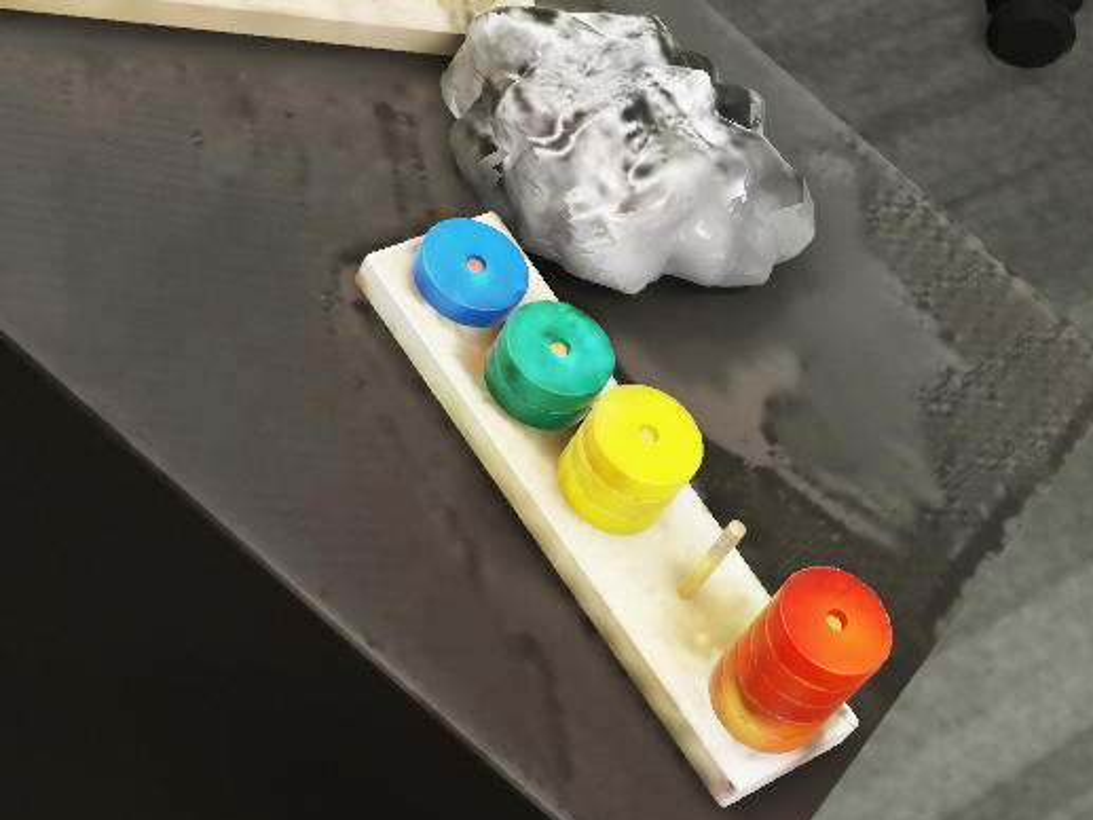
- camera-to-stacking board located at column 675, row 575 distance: 32.3 inches.
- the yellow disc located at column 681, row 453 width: 1.4 inches.
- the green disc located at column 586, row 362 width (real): 1.4 inches.
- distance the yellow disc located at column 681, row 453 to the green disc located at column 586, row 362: 1.7 inches.
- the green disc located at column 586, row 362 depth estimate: 32.5 inches.
